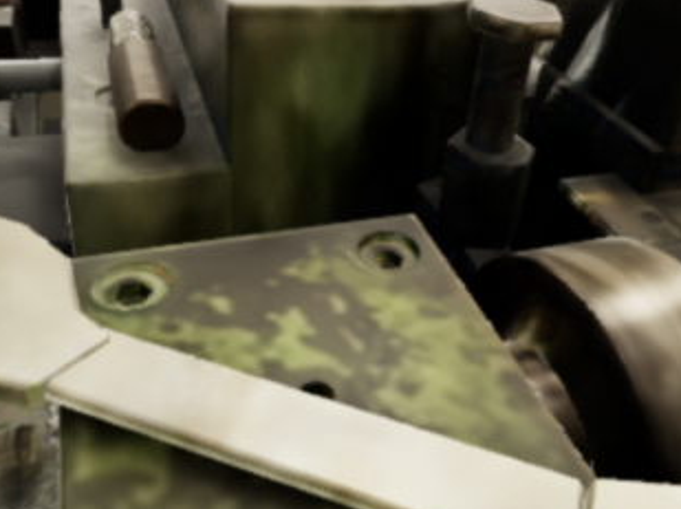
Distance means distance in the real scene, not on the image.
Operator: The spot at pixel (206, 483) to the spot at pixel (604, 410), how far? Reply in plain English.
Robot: The distance is about 8.8cm.
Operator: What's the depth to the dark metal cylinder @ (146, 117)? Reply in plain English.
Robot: About 24.4cm from the camera.
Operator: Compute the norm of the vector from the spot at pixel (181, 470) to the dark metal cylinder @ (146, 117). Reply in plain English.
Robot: 14.0cm
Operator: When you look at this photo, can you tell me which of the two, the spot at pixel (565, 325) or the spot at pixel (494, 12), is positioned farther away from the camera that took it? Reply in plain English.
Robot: That would be the spot at pixel (494, 12).
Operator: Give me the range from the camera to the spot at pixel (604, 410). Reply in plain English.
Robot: Around 16.2cm.
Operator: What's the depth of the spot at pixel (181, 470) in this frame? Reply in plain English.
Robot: Roughly 13.8cm.
